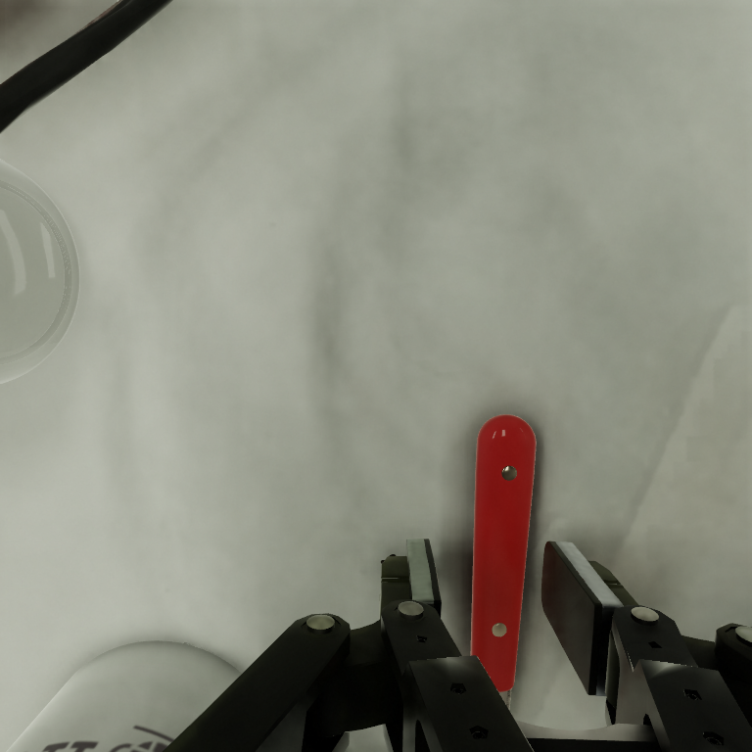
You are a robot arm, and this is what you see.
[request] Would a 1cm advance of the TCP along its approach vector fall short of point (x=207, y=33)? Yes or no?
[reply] yes
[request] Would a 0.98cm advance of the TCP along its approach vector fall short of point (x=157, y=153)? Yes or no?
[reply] yes
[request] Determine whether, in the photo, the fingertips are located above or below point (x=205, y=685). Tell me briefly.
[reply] In the photo, the fingertips are above point (x=205, y=685).
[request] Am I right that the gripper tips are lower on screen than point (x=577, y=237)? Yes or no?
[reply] Yes.
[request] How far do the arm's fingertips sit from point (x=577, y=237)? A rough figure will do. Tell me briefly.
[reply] 10cm away.
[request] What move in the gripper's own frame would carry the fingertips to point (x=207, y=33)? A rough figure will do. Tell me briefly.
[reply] Move 8cm left, 16cm up and 2cm forward.
